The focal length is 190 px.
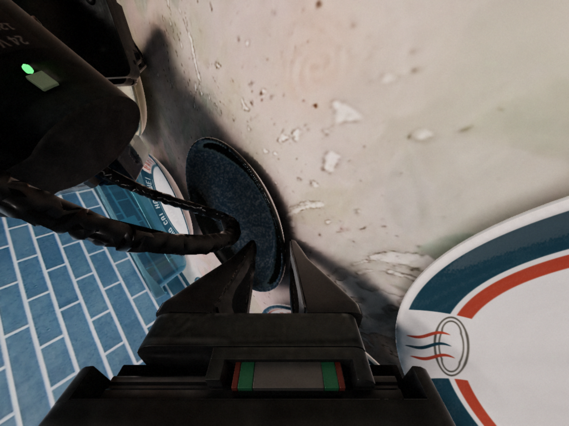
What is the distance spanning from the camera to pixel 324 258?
0.450 ft

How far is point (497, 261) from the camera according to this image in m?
0.063

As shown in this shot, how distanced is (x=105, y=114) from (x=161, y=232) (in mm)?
57

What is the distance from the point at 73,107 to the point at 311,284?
111mm

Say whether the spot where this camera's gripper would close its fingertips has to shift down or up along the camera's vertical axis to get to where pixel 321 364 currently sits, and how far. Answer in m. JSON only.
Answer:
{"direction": "down", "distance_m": 0.017}

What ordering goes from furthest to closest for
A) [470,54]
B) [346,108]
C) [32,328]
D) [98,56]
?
1. [32,328]
2. [98,56]
3. [346,108]
4. [470,54]

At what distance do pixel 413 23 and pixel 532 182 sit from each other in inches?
2.63

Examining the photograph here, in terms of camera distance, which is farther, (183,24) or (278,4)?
(183,24)

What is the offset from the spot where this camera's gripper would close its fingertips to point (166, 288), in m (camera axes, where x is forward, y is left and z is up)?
(0.411, 0.337, -0.194)

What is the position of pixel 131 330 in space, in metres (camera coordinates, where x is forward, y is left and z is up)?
(0.471, 0.380, -0.293)

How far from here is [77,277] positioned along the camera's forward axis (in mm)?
508

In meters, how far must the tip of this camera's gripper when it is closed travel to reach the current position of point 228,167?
0.084

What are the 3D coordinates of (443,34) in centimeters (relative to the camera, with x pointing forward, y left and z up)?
(6.3, -5.3, 5.9)

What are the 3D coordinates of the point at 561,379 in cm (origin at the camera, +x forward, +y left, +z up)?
(7.0, -10.2, -6.1)

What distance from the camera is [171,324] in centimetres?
6.2

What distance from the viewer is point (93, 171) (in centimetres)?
10.6

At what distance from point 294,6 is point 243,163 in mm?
82

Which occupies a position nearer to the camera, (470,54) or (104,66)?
(470,54)

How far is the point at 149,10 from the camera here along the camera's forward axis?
173 mm

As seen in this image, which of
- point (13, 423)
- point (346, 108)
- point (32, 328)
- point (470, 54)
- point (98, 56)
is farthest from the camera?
point (32, 328)

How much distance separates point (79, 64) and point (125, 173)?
12.6cm

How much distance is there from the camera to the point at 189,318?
6.4 cm

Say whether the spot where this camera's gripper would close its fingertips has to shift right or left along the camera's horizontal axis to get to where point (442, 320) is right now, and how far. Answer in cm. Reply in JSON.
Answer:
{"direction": "right", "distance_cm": 8.0}

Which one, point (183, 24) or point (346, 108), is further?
point (183, 24)

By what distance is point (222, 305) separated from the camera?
0.244 ft

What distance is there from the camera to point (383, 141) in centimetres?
8.5

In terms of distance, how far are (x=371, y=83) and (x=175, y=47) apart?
0.182 metres
